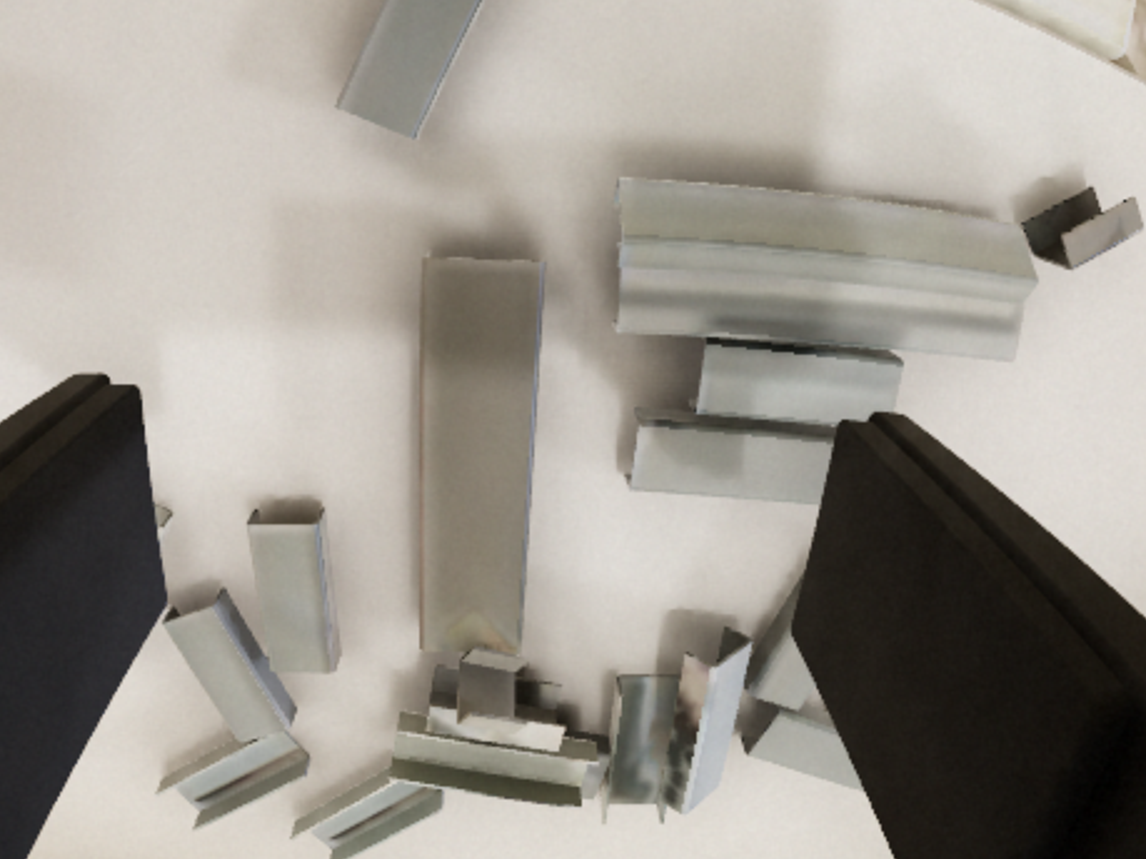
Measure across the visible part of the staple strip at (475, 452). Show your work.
True span ~ 1.3 cm
Endpoints: (420, 450), (534, 455)
Span in pixels = sqrt((534 - 420)**2 + (455 - 450)**2) = 114 px
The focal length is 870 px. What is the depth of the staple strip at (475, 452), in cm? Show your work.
Depth = focal length * true span / span in pixels = 870 * 1.3 / 114 = 9.9 cm
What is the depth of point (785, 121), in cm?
8.6
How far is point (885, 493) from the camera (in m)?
0.062
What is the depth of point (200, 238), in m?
0.092
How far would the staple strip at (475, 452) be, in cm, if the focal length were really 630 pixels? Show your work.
Depth = focal length * true span / span in pixels = 630 * 1.3 / 114 = 7.2 cm
